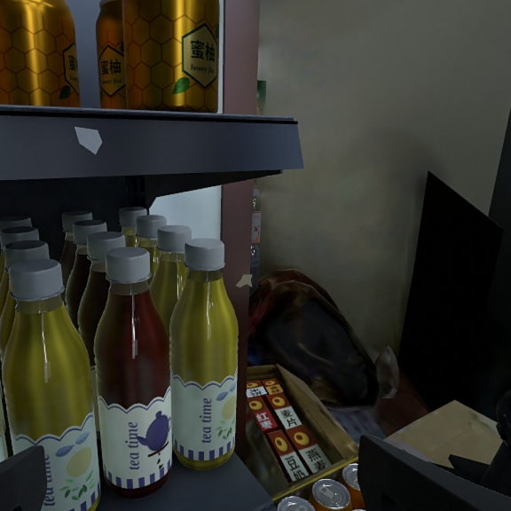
closer object to fingertips the surface at (9, 322) vs the surface at (19, 121) - the surface at (19, 121)
left or right from the gripper to the dark red tea bottle at (129, 427) - left
the yellow tea bottle at (195, 406) left/right from fingers - left: 0.8 centimeters
fingertips to the surface at (66, 210) - 41.9 centimeters
TCP to the dark red tea bottle at (129, 427) along tool axis - 18.1 centimeters
